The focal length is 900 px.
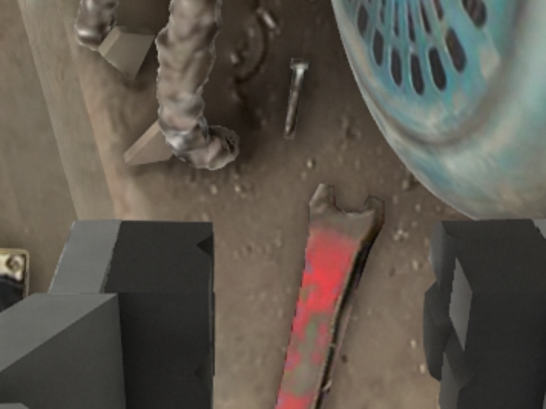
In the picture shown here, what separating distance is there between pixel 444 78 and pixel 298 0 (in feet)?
0.478

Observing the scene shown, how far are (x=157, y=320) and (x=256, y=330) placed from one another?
1.086 ft

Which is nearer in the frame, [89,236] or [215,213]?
[89,236]

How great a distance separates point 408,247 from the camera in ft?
1.397

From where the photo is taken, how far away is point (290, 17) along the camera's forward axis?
41.4 centimetres

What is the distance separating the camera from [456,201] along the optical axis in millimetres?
315

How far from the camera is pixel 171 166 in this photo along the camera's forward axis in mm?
401

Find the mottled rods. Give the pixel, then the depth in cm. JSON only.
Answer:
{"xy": [184, 42], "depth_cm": 33.7}

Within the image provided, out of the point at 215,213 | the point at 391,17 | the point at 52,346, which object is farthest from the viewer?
the point at 215,213

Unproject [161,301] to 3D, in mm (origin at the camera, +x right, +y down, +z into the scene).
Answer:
(-10, 9, 80)

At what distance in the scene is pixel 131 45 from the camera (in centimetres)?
37.6

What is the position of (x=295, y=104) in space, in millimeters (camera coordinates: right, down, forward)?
(10, -45, 408)

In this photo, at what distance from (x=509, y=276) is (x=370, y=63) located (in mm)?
269

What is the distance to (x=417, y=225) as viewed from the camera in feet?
1.400

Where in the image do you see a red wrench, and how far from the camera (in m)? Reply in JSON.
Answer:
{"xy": [347, 236], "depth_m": 0.415}

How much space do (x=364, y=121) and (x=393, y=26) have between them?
107 millimetres

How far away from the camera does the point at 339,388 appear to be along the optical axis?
1.370ft

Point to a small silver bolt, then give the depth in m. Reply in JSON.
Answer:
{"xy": [301, 63], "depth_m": 0.406}

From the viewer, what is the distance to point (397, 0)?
0.308m
